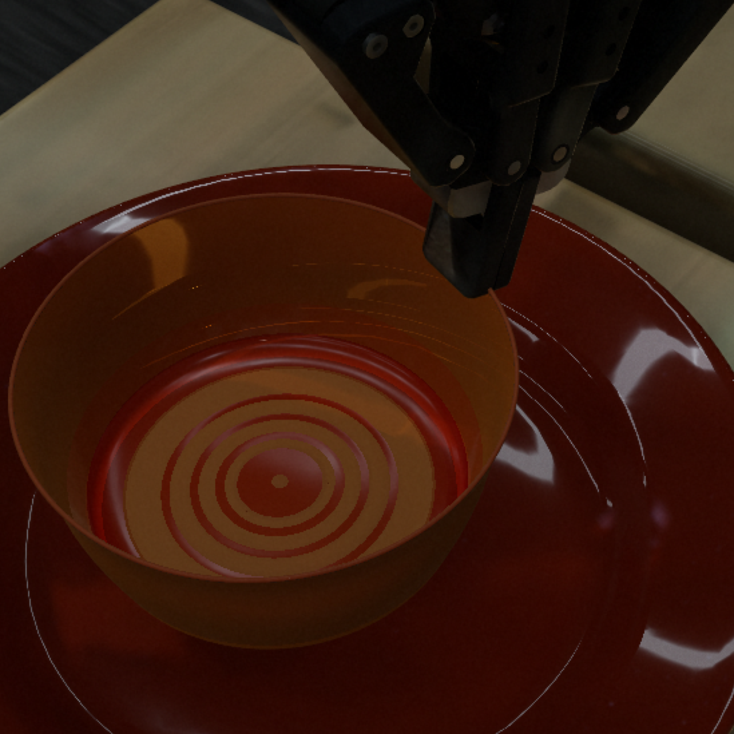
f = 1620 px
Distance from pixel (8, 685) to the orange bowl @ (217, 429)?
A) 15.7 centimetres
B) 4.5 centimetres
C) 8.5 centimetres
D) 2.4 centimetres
C
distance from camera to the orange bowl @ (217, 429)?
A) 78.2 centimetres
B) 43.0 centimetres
B
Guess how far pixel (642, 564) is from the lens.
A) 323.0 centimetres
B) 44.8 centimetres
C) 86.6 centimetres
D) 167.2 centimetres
B
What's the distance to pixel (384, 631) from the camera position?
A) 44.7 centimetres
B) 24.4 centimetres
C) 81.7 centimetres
A
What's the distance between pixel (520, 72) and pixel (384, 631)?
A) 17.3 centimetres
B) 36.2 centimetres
A
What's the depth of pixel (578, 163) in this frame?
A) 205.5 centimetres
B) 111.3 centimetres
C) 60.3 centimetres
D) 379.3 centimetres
C
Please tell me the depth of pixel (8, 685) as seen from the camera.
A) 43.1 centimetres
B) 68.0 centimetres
A
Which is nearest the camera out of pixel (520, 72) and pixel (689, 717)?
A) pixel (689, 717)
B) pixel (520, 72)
B
